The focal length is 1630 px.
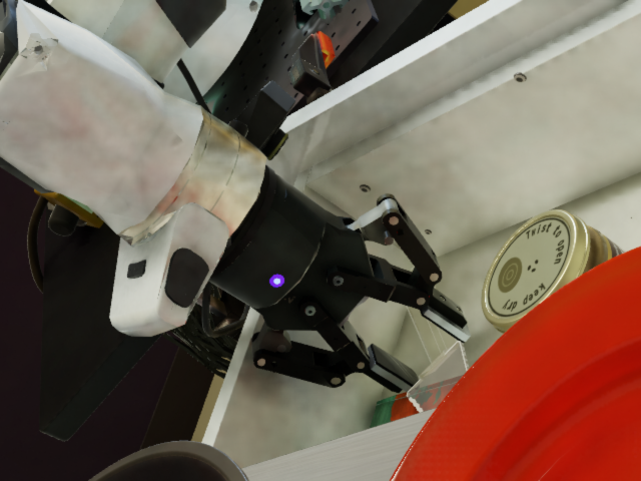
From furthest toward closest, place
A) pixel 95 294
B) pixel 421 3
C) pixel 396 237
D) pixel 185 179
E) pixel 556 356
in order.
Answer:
pixel 95 294 → pixel 421 3 → pixel 396 237 → pixel 185 179 → pixel 556 356

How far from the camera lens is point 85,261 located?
4.991ft

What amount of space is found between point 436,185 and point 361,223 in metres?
0.10

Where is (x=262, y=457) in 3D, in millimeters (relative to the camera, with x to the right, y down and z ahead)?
(-36, 136, 1020)

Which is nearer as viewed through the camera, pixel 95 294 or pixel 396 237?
pixel 396 237

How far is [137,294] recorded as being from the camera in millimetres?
920

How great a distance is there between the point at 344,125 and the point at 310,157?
0.167 feet

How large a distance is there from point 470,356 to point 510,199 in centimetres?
10.5

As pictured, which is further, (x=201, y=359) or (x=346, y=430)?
(x=201, y=359)

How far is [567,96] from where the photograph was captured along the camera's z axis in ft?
3.10

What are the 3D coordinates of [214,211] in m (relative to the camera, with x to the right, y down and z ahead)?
(-0.059, -0.016, 0.916)

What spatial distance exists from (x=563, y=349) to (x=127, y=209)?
38.1 centimetres

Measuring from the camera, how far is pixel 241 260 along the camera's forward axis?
0.94 m

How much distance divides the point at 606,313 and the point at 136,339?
0.81m

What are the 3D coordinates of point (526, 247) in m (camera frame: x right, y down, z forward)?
(0.109, 0.003, 0.866)

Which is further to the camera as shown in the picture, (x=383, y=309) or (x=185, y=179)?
(x=383, y=309)

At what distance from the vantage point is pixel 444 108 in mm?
997

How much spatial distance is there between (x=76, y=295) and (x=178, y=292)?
0.60 m

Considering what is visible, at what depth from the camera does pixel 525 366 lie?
23.61 inches

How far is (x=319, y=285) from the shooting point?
98.4cm

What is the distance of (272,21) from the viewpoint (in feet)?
4.72

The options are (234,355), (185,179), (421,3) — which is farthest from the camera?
(421,3)

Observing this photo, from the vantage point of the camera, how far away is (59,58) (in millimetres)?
874
